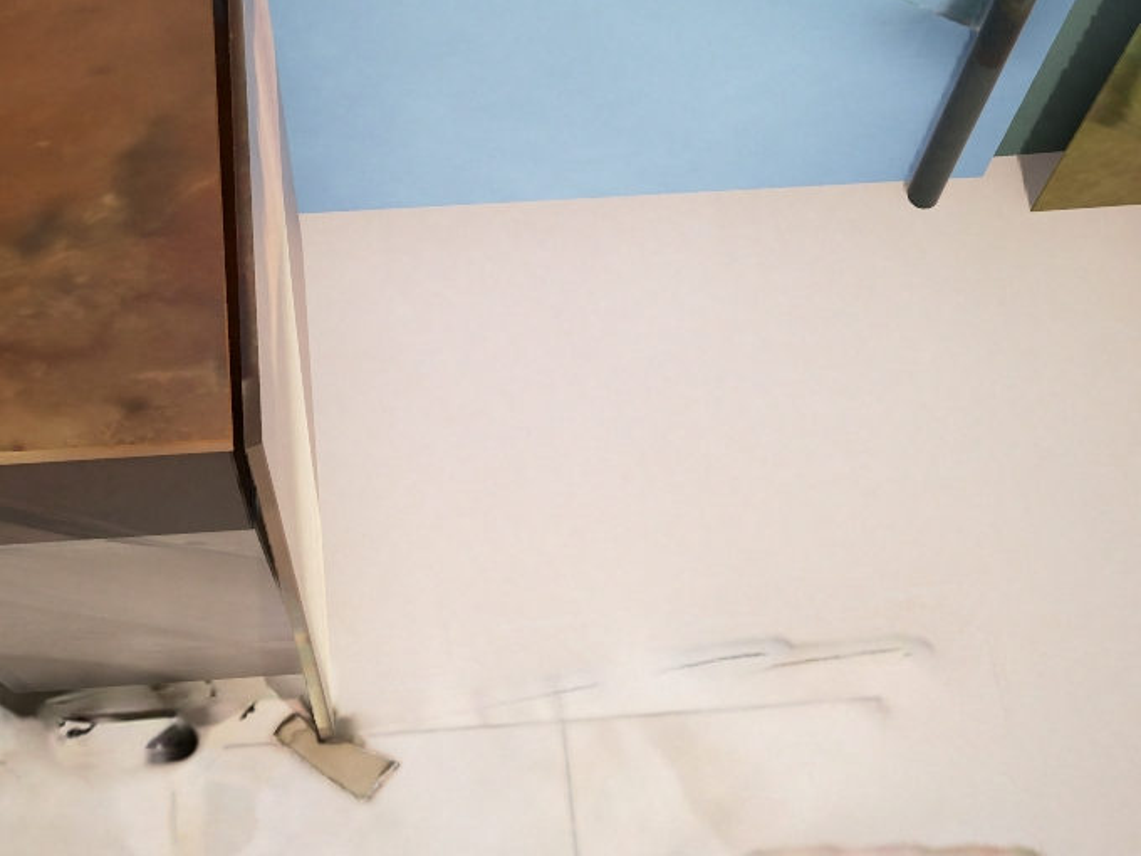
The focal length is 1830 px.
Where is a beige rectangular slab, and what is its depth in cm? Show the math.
Location: (363, 767)
Edge pixels: (285, 716), (378, 783)
Apparent span = sqrt((378 - 285)**2 + (783 - 716)**2) = 115 px
Real span ~ 11.5 cm
Depth = focal length * real span / apparent span = 1830 * 11.5 / 115 = 183.0 cm
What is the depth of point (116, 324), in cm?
117.4
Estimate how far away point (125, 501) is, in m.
1.233
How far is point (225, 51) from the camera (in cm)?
141.9
